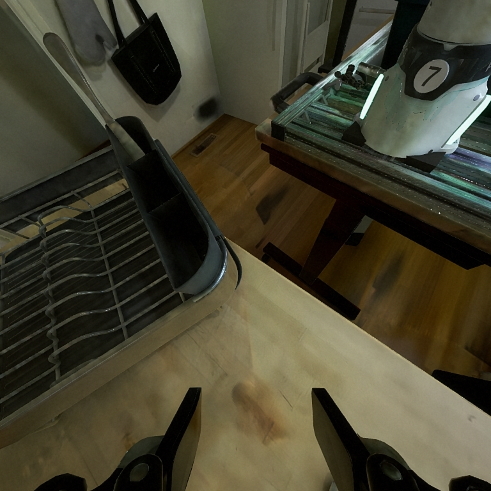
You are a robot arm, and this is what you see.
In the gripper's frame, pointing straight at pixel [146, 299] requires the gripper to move up.
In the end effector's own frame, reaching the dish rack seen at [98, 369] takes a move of 14.3 centimetres left, 2.2 centimetres down and 7.6 centimetres forward.
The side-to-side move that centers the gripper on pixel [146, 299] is 15.2 centimetres left.
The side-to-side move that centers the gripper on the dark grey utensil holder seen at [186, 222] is 8.6 centimetres left.
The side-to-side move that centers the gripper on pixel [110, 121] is 21.0 centimetres left.
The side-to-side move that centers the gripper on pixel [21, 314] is 36.4 centimetres left.
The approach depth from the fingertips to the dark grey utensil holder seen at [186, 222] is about 13.3 centimetres.
